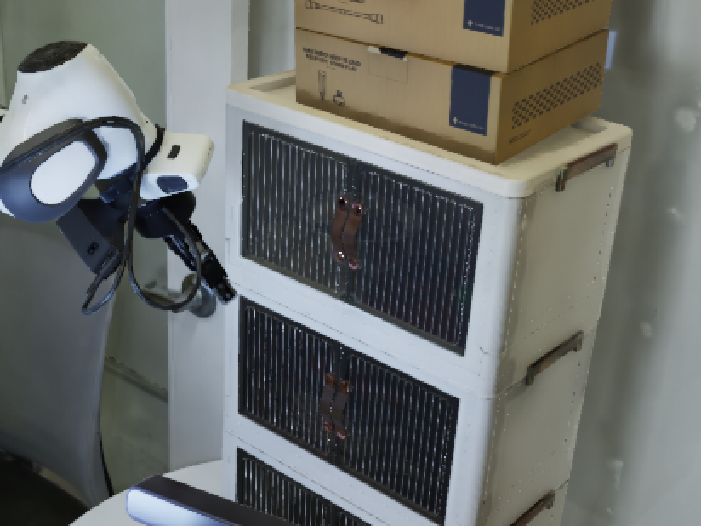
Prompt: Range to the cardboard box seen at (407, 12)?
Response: 4.1 feet

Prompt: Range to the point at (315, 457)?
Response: 5.1 feet

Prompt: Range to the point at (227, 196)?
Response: 4.9 feet

